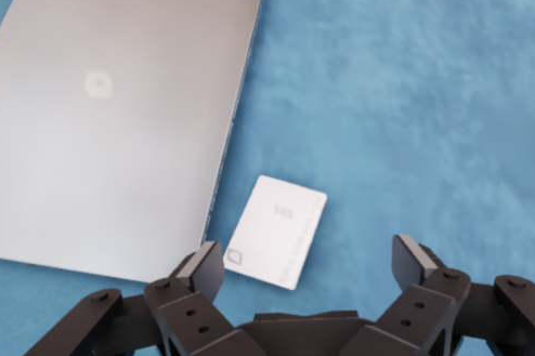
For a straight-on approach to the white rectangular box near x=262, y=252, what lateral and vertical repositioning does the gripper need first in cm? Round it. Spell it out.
left: three centimetres and down: two centimetres
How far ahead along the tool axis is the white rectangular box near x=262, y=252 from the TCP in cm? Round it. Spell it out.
five centimetres
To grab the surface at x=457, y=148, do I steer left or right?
right
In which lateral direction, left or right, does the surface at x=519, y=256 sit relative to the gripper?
right
